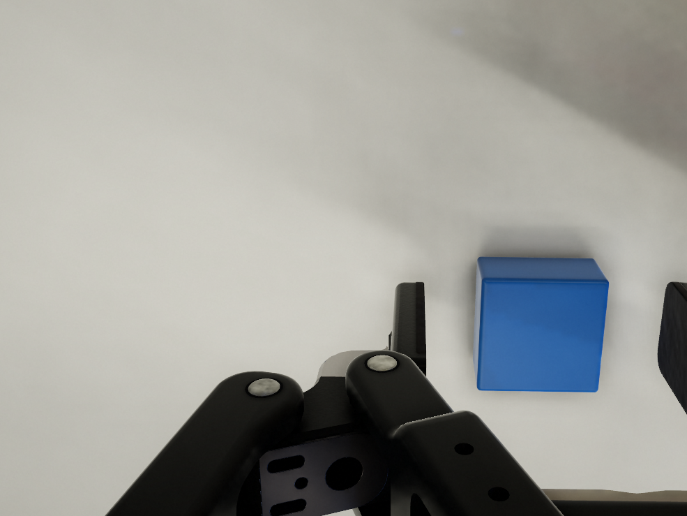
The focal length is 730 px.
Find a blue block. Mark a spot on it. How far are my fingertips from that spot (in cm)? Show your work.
Where the fingertips would meet: at (539, 313), depth ≈ 16.9 cm
Blue block: at (535, 327), depth ≈ 16.8 cm
Ahead = object depth − fingertip depth = 16.8 − 16.9 = -0.1 cm
Right of the fingertips ≈ -0.1 cm
Down from the fingertips ≈ 0.3 cm
Straight-line distance = √(ahead² + right² + down²) = √((-0.1)² + (-0.1)² + 0.3²) = 0.3 cm
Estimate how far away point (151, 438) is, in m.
0.196
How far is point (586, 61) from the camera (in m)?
0.166
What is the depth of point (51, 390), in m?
0.191
